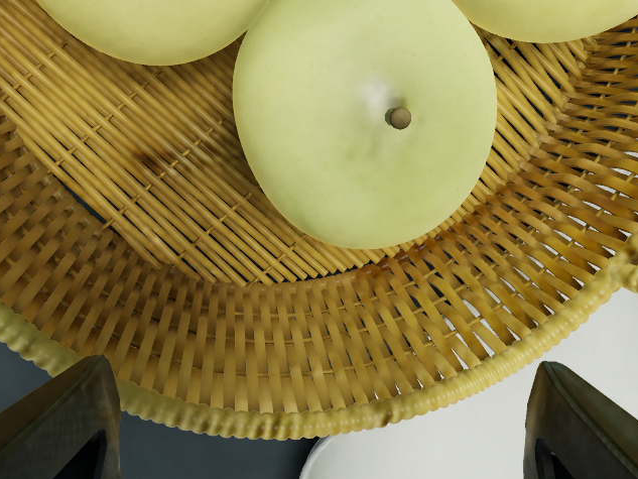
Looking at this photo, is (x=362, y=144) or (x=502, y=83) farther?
(x=502, y=83)

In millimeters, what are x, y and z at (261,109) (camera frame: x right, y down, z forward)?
(-14, -32, 146)

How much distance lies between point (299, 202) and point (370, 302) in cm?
6.6

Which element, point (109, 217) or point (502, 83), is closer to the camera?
point (109, 217)

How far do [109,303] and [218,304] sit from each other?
0.147 feet

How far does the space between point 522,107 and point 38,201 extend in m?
0.173

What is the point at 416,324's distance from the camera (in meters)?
0.187

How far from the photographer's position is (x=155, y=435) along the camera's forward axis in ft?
0.749

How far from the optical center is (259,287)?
218 mm

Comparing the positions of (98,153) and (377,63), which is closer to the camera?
(377,63)

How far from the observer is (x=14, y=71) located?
7.44 inches

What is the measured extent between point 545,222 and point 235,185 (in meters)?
0.107

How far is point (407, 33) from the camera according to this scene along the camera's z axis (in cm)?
13.5

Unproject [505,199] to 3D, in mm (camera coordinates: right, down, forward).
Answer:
(69, -15, 218)

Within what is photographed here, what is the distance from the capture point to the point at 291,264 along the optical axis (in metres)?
0.220

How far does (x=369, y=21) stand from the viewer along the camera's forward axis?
136mm

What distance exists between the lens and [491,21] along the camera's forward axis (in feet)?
0.585
